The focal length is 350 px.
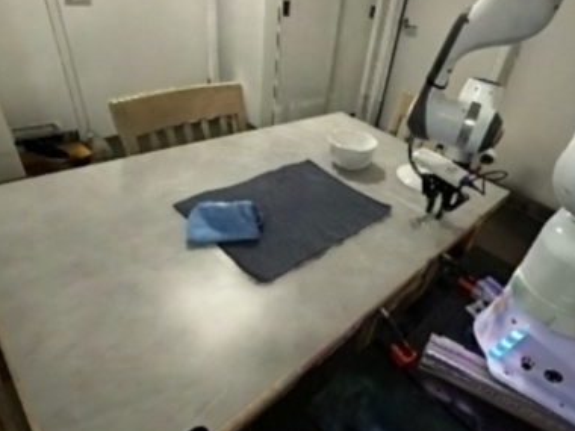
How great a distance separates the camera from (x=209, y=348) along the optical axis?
57.0 cm

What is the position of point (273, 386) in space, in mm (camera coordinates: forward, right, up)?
(524, -14, -247)

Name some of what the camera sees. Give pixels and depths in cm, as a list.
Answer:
- blue cloth (203, 221): 77.6 cm
- white bowl (345, 150): 101.1 cm
- dark blue placemat (320, 217): 86.1 cm
- chair (153, 115): 108.3 cm

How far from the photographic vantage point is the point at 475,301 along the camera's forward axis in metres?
0.685

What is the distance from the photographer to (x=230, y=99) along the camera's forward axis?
1.239 m

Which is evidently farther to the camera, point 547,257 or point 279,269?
point 279,269

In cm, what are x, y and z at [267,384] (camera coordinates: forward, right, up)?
(52.5, -2.3, -24.5)

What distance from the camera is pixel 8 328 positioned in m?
0.587

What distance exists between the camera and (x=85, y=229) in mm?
776

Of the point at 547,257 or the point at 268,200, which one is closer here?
the point at 547,257

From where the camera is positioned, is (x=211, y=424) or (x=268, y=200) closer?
(x=211, y=424)

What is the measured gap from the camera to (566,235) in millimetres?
412

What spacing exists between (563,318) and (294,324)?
40.1cm

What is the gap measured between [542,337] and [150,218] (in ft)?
2.488

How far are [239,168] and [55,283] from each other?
0.510 meters

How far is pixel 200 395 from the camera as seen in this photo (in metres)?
0.512

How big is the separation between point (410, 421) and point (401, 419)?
0.045ft

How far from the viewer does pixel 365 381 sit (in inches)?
21.97
